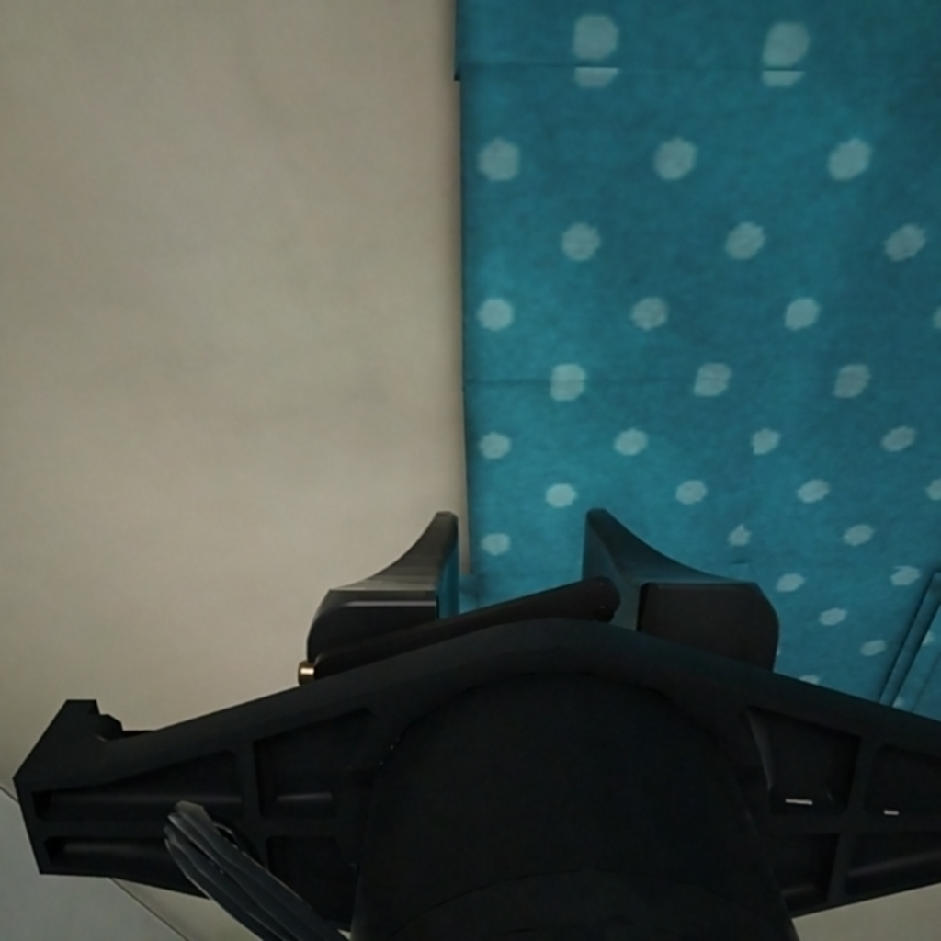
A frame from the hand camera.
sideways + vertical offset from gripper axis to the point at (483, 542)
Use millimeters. left 9 millimeters; down 12 millimeters
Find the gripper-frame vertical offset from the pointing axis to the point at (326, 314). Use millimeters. up 59 millimeters
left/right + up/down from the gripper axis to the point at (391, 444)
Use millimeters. left 34 millimeters; up 20 millimeters
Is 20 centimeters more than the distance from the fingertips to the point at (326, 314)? yes
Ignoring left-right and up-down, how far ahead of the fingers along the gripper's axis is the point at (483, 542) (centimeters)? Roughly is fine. 3 centimeters
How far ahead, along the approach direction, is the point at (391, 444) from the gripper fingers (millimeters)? 23 millimeters
